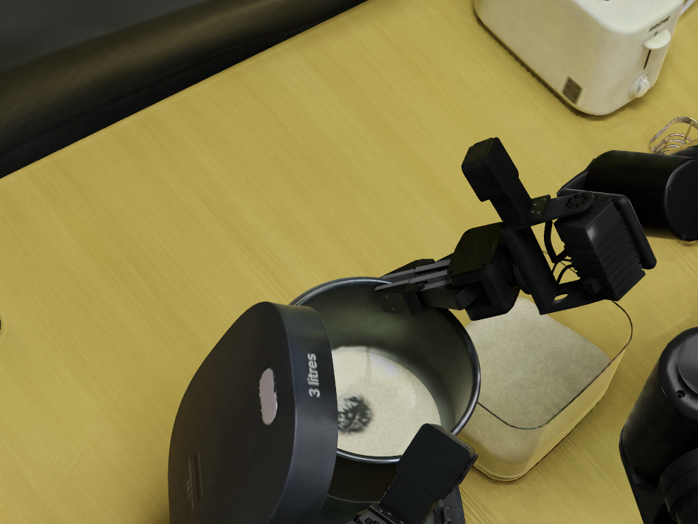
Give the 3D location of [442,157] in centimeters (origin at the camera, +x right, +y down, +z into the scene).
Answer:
(10.8, -11.9, 278.7)

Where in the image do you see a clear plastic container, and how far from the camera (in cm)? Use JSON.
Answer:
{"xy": [504, 456], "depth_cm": 249.1}

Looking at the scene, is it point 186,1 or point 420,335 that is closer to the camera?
point 420,335

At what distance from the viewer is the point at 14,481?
8.079 feet

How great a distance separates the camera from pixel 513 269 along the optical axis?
7.362 feet

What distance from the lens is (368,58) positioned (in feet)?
9.383

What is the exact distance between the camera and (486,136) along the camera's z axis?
9.236ft

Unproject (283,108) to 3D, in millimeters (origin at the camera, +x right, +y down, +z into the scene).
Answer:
(-75, -177, 2798)

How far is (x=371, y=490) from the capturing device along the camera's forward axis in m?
2.261

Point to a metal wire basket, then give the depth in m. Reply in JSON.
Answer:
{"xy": [659, 149], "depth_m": 2.755}

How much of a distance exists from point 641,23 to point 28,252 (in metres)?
0.730

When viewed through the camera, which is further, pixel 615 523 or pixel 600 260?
pixel 615 523

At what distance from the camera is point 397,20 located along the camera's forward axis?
9.517ft

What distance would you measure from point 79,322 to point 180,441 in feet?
1.165

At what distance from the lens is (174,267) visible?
2645 millimetres

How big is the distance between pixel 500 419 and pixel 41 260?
1.780 feet

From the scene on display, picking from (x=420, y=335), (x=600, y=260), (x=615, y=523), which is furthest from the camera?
(x=615, y=523)

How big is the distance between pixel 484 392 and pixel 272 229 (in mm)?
316

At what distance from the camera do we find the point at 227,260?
2.661 m
